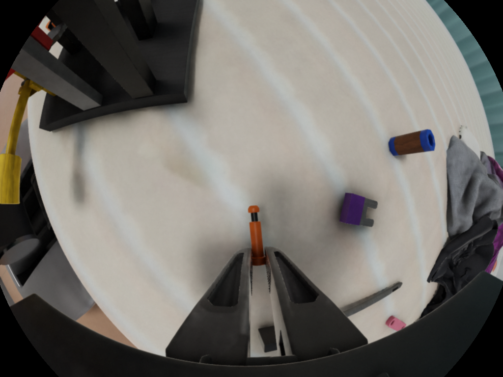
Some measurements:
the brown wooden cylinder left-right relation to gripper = right
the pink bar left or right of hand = right
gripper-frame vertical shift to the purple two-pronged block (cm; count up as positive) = +1.9
